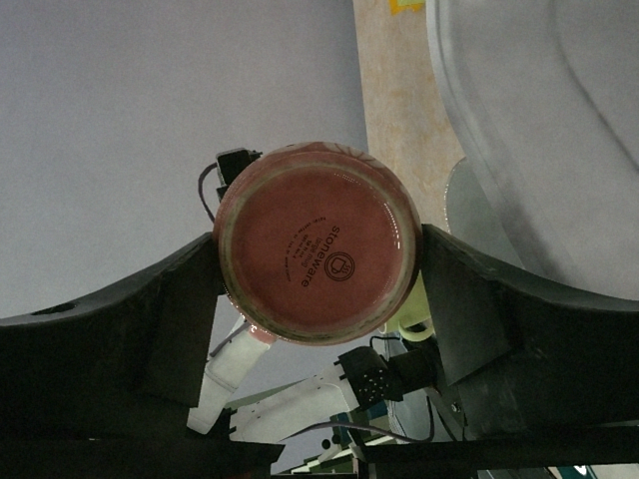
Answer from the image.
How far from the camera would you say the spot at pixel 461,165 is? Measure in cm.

21.7 centimetres

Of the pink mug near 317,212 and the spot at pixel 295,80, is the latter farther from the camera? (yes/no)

Yes

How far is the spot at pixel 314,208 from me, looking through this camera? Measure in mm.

135 millimetres

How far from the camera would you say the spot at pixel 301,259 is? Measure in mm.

140 millimetres

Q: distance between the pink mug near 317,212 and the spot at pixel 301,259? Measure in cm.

2.1 centimetres

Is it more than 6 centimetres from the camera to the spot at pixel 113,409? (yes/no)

Yes

